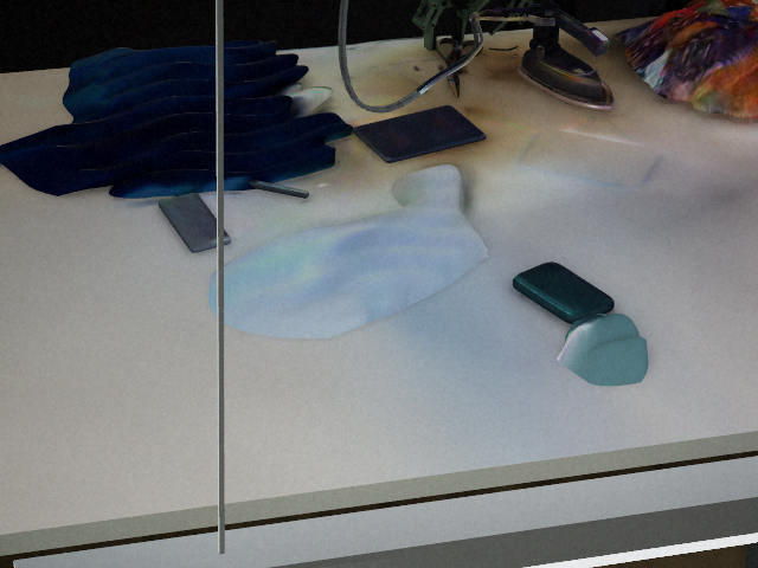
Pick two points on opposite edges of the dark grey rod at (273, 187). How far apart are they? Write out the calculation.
Actual size ≈ 10.4 cm
Edge pixels: (248, 183), (309, 195)
Apparent size = sqrt((309 - 248)^2 + (195 - 183)^2) = 62 px
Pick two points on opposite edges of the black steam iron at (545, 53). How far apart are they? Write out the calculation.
Actual size ≈ 14.4 cm
Edge pixels: (529, 82), (569, 15)
Apparent size = sqrt((569 - 529)^2 + (82 - 15)^2) = 78 px
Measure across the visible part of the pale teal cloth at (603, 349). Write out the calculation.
Actual size ≈ 12.5 cm
Edge pixels: (562, 349), (647, 349)
Apparent size = 647 - 562 = 85 px
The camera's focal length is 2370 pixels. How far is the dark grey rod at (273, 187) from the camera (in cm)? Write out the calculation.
Distance = focal length * actual size / apparent size = 2370 * 10.4 / 62 = 397.5 cm
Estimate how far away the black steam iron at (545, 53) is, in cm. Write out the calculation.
Distance = focal length * actual size / apparent size = 2370 * 14.4 / 78 = 437.5 cm
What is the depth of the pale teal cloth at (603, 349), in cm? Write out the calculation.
Distance = focal length * actual size / apparent size = 2370 * 12.5 / 85 = 348.5 cm
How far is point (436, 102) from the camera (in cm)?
416.4
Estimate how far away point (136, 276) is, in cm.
364.3
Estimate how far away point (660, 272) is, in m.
3.701
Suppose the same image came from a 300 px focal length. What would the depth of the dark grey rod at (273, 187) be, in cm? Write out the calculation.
Distance = focal length * actual size / apparent size = 300 * 10.4 / 62 = 50.3 cm
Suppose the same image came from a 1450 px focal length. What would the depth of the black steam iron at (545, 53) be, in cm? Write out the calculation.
Distance = focal length * actual size / apparent size = 1450 * 14.4 / 78 = 267.7 cm
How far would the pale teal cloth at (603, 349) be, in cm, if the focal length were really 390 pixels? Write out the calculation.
Distance = focal length * actual size / apparent size = 390 * 12.5 / 85 = 57.4 cm
